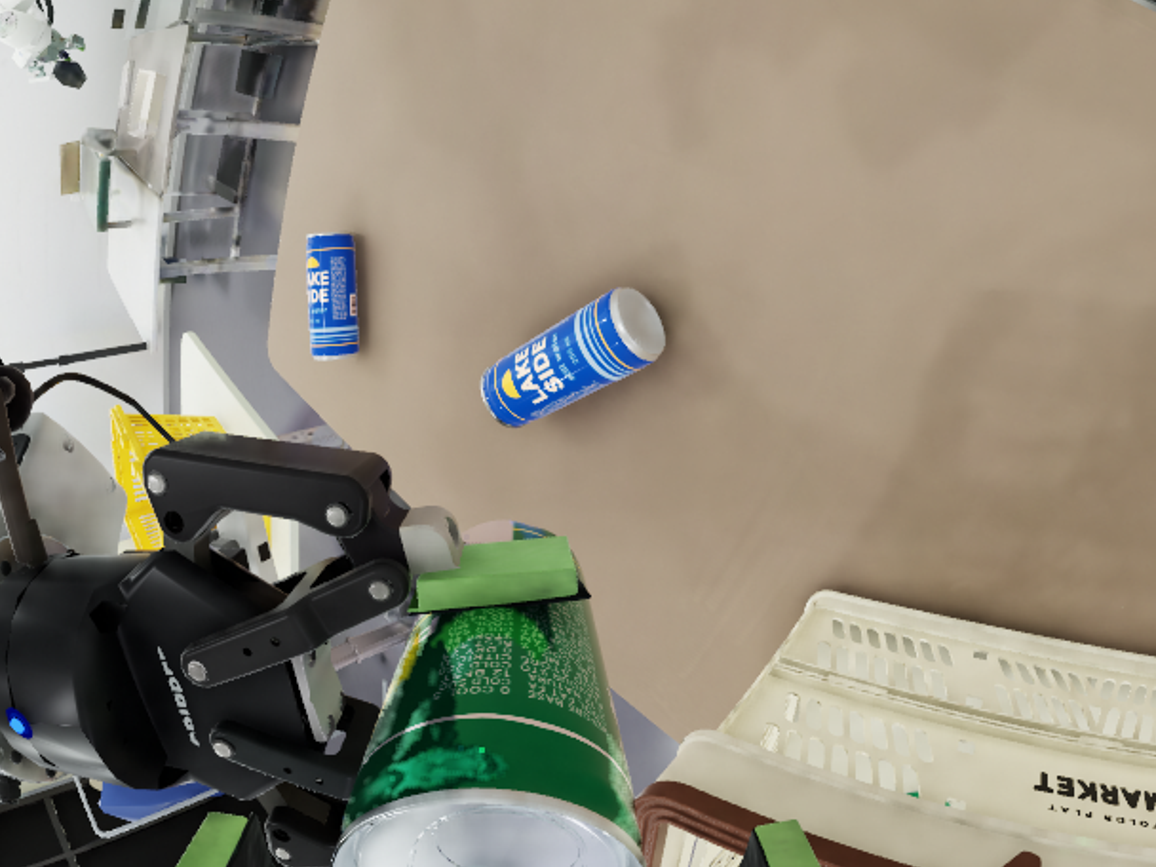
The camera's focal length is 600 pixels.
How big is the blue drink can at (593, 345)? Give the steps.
Actual size: about 14.1 cm
Opposite edges: (483, 401), (657, 313)
Size in pixels = sqrt((657 - 483)^2 + (401 - 313)^2) = 195 px
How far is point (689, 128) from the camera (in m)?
0.346
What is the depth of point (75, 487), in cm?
18.2
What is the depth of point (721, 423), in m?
0.373
